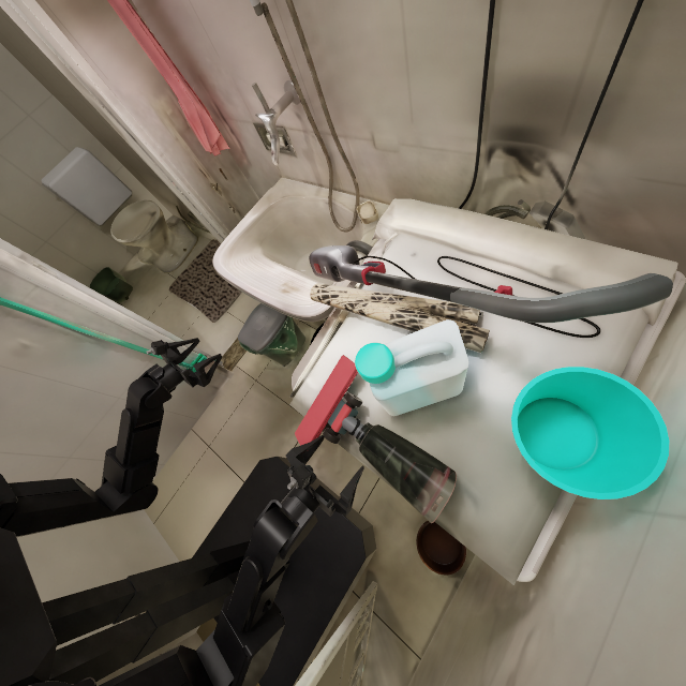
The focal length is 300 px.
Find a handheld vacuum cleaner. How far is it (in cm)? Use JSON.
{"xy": [415, 480], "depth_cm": 50.6}
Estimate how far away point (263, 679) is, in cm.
106.4
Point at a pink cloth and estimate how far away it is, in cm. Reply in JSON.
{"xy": [168, 68], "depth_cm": 89.7}
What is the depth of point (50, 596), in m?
1.061
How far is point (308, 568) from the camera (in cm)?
116.4
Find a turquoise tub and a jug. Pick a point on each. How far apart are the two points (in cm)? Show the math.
Turquoise tub: at (560, 414), depth ≈ 53.0 cm
Jug: at (436, 366), depth ≈ 47.6 cm
Gap in the image plane ≈ 24.8 cm
Depth gap = 53.0 - 47.6 = 5.4 cm
Total distance = sqrt(gap in the image plane^2 + depth gap^2) = sqrt(24.8^2 + 5.4^2) = 25.4 cm
